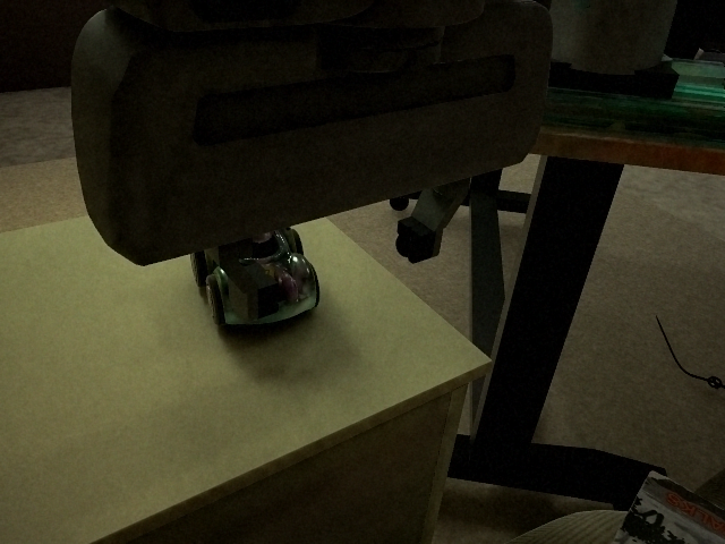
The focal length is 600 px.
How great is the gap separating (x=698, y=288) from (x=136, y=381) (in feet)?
6.017

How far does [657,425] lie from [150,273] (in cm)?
125.0

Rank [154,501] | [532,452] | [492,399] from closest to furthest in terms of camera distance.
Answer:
[154,501], [492,399], [532,452]

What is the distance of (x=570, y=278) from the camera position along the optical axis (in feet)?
2.639

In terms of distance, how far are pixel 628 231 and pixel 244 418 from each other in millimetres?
1998

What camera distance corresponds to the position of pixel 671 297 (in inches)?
67.45

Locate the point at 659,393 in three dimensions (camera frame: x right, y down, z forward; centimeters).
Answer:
(68.6, 28.1, 138.0)

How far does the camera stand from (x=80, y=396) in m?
0.285

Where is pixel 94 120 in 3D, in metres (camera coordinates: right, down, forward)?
(-0.078, -0.044, 0.174)

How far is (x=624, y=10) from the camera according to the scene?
2.125 feet

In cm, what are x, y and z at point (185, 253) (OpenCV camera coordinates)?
(-6.0, -0.6, 20.2)

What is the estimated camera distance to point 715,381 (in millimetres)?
1379

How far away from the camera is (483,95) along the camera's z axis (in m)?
0.249

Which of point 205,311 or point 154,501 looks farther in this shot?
point 205,311

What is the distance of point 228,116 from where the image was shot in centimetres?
18.8

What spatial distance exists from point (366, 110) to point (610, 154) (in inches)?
21.58

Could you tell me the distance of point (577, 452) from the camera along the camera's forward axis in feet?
3.488

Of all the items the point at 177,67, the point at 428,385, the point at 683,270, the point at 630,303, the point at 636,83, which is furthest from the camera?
the point at 683,270

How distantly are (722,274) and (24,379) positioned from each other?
199.7 centimetres

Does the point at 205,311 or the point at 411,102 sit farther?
the point at 205,311

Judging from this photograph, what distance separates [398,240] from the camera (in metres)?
0.301

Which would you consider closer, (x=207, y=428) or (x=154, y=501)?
(x=154, y=501)

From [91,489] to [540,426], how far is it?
1.163 m
